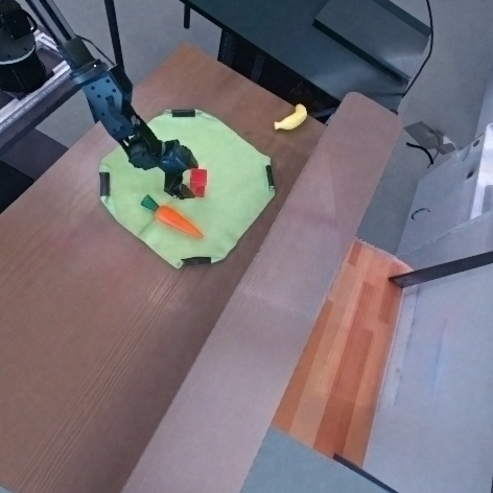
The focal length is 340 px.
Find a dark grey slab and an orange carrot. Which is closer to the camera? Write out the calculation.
Dark grey slab: at (375, 28), depth ≈ 111.8 cm
Orange carrot: at (166, 212), depth ≈ 58.9 cm
Depths: 58.9 < 111.8
Closer to the camera: orange carrot
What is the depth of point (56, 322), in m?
0.51
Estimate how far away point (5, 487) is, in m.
0.42
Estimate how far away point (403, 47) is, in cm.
111.8
